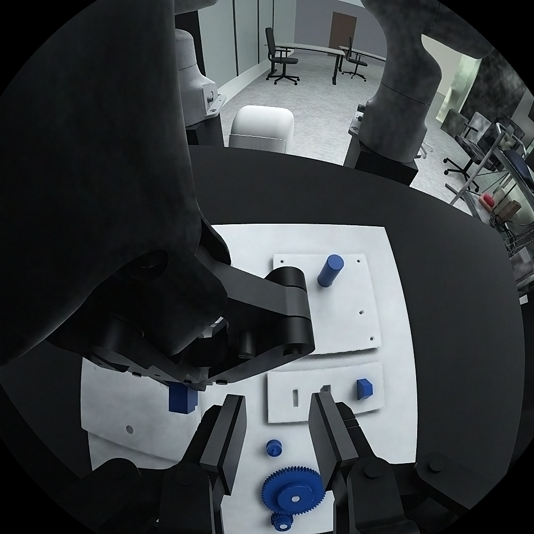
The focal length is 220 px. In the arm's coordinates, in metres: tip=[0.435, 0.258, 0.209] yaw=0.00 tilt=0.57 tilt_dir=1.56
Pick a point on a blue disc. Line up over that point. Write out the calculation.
Blue disc: at (278, 487)
Spot straight below the gripper: (270, 390)
Offset right in the image ≈ 0.008 m
Offset up in the image ≈ -0.105 m
Image right, in the arm's axes = (cos(yaw), sin(yaw)) = (cos(0.00), sin(0.00)) = (1.000, 0.000)
Image up, in the arm's axes = (-sin(yaw), cos(yaw)) = (0.000, 1.000)
Move = offset right * image right + offset up * image up = 0.008 * (1.000, 0.000) + (-0.105) * (0.000, 1.000) = (0.008, -0.105) m
New position = tip + move = (0.435, 0.258) + (0.008, -0.105) = (0.443, 0.153) m
Distance to move = sqrt(0.008^2 + (-0.105)^2) = 0.105 m
Lined up to begin with (within 0.02 m)? 0.105 >= 0.02, so no
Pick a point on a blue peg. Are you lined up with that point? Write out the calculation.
Blue peg: at (330, 271)
Spot straight below the gripper: (270, 390)
Offset right in the image ≈ 0.054 m
Offset up in the image ≈ 0.105 m
Image right, in the arm's axes = (cos(yaw), sin(yaw)) = (cos(0.00), sin(0.00)) = (1.000, 0.000)
Image up, in the arm's axes = (-sin(yaw), cos(yaw)) = (0.000, 1.000)
Move = offset right * image right + offset up * image up = 0.054 * (1.000, 0.000) + 0.105 * (0.000, 1.000) = (0.054, 0.105) m
New position = tip + move = (0.435, 0.258) + (0.054, 0.105) = (0.489, 0.363) m
Distance to move = sqrt(0.054^2 + 0.105^2) = 0.118 m
Lined up (within 0.02 m)? 0.118 >= 0.02, so no
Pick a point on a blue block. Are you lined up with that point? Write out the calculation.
Blue block: at (362, 392)
Spot straight below the gripper: (270, 390)
Offset right in the image ≈ 0.084 m
Offset up in the image ≈ -0.007 m
Image right, in the arm's axes = (cos(yaw), sin(yaw)) = (cos(0.00), sin(0.00)) = (1.000, 0.000)
Image up, in the arm's axes = (-sin(yaw), cos(yaw)) = (0.000, 1.000)
Move = offset right * image right + offset up * image up = 0.084 * (1.000, 0.000) + (-0.007) * (0.000, 1.000) = (0.084, -0.007) m
New position = tip + move = (0.435, 0.258) + (0.084, -0.007) = (0.519, 0.251) m
Distance to move = sqrt(0.084^2 + (-0.007)^2) = 0.084 m
Lined up (within 0.02 m)? 0.084 >= 0.02, so no
